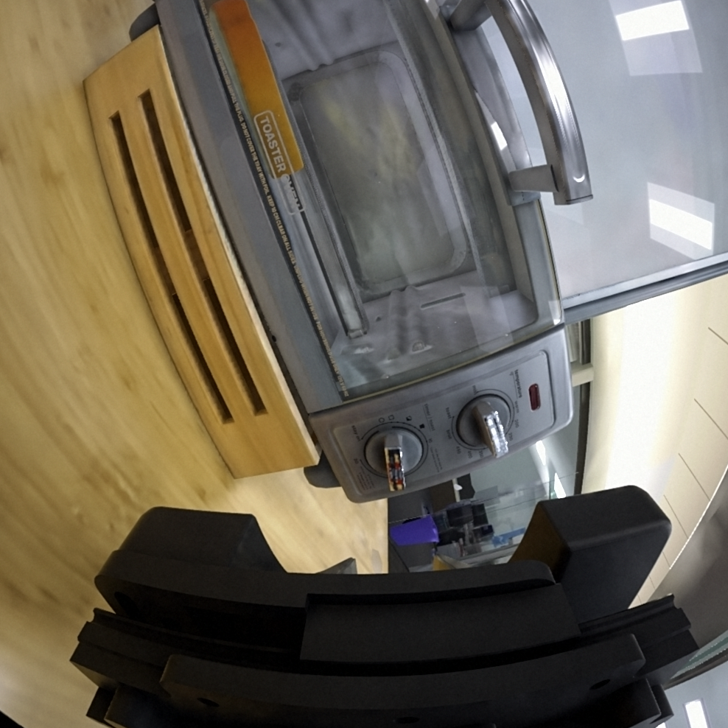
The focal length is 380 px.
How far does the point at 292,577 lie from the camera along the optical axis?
0.127ft

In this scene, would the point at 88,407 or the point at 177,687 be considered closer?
the point at 177,687

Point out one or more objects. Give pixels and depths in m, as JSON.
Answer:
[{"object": "grey toaster oven", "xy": [385, 295], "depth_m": 0.201}, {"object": "wooden slotted stand", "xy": [273, 427], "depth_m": 0.229}]

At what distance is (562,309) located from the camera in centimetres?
22.6

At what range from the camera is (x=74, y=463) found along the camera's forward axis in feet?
0.429

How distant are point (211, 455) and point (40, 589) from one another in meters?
0.148

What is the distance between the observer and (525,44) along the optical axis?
0.119 metres

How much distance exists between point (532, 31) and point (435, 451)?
24.4 centimetres

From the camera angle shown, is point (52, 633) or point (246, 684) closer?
point (246, 684)

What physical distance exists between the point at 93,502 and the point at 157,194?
0.165 m

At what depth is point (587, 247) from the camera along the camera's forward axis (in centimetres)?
53.7

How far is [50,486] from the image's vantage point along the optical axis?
115 millimetres

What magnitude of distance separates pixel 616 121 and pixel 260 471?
26.27 inches

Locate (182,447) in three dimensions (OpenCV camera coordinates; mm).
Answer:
(-109, 50, 209)

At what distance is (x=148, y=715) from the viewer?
27 mm

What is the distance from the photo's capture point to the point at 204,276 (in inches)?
8.03

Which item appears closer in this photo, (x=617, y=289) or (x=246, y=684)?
(x=246, y=684)

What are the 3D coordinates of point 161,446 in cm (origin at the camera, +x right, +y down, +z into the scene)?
(-11.4, 4.6, 19.1)
